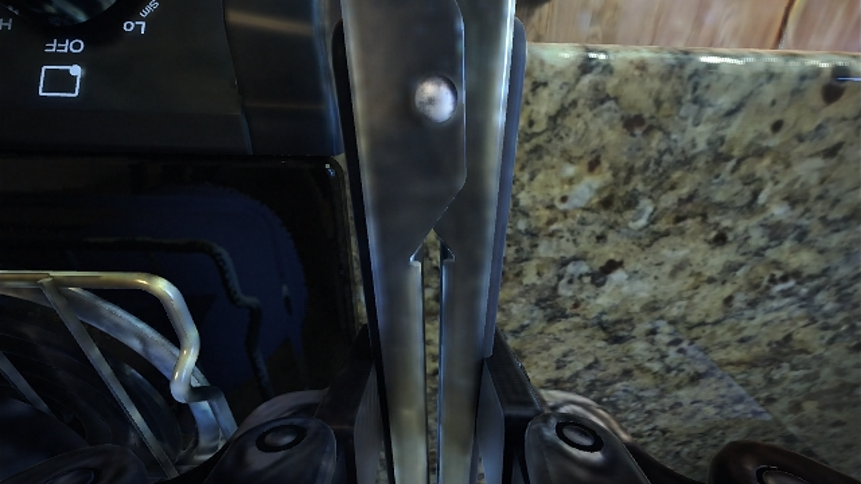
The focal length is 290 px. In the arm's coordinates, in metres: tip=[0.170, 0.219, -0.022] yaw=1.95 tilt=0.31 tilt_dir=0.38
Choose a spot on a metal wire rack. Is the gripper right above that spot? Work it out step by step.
Metal wire rack: pixel (140, 281)
Going straight down, the gripper lands at: (431, 248)
Gap right in the image ≈ -0.110 m
Gap up in the image ≈ 0.001 m
Image right, in the arm's axes = (cos(yaw), sin(yaw)) = (cos(1.95), sin(1.95)) = (-0.370, 0.929)
Image up, in the arm's axes = (-sin(yaw), cos(yaw)) = (-0.929, -0.370)
Move = gap right × image right + gap up × image up = -0.110 × (-0.370, 0.929) + 0.001 × (-0.929, -0.370) = (0.040, -0.103) m
Target = tip + move = (0.170, 0.219) + (0.040, -0.103) = (0.210, 0.116) m
Length of the move = √(0.040² + (-0.103)²) = 0.110 m
Lined up (within 0.02 m)? 0.110 ≥ 0.02, so no
